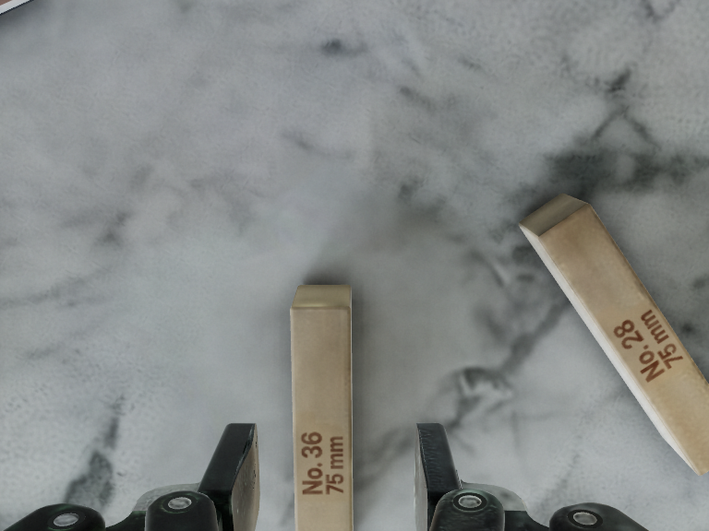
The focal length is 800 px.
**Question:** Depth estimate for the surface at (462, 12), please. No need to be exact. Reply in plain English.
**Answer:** It's roughly 20 centimeters from the lens.

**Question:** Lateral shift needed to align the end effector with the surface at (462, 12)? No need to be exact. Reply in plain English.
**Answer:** That's 3 centimeters right.

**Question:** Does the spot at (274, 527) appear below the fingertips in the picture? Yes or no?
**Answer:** Yes.

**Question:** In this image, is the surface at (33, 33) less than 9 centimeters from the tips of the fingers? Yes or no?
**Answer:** no

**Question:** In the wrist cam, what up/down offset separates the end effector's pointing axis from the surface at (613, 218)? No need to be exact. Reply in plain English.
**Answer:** Should be 5 centimeters up.

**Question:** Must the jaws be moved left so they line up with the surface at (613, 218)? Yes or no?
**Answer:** no

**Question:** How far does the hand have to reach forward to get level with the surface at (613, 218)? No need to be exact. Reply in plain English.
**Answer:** Something like 4 centimeters.

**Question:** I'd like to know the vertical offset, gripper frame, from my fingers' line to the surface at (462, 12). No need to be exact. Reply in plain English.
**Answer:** 10 centimeters up relative to the gripper axis.

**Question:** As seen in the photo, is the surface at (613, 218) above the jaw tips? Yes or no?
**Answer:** Yes.

